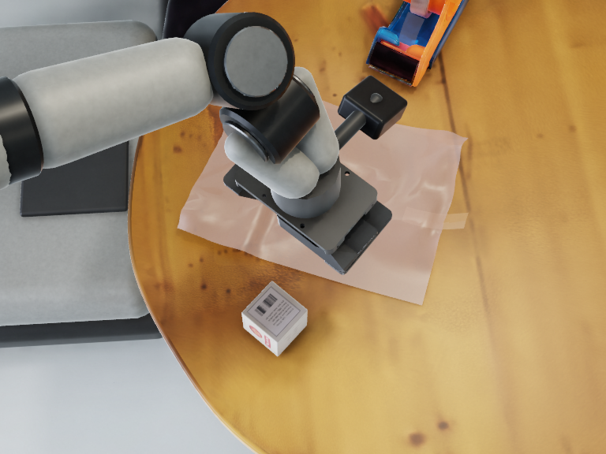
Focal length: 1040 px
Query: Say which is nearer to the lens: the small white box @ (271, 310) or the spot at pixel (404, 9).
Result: The small white box @ (271, 310)
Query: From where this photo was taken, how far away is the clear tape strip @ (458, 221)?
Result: 101.1 cm
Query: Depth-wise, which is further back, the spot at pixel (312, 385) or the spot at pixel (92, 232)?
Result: The spot at pixel (92, 232)
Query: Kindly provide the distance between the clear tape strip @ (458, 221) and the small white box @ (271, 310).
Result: 20.5 cm
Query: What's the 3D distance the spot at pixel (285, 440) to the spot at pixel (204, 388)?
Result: 9.0 cm
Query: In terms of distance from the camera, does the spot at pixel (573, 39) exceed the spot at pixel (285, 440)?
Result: Yes
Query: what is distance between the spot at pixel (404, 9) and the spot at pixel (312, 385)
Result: 42.5 cm
